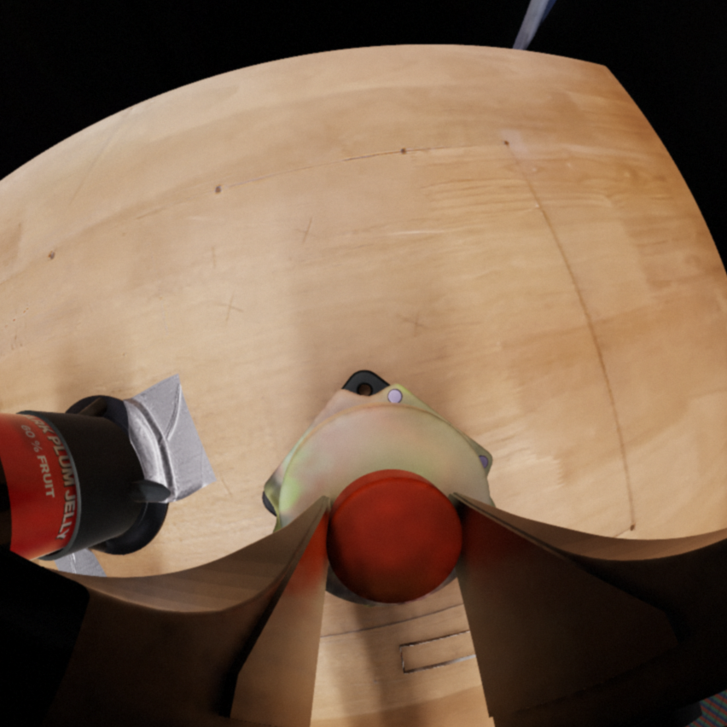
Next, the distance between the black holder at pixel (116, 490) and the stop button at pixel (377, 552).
Approximately 148 millimetres
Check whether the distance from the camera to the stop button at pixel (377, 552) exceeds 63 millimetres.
Yes
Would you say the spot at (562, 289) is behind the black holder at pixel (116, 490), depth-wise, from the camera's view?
Yes
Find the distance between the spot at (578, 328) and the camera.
Approximately 220 millimetres
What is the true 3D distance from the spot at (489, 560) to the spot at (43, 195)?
Approximately 409 millimetres
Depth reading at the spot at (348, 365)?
Approximately 210 millimetres
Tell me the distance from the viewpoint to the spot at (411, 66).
Approximately 256 millimetres
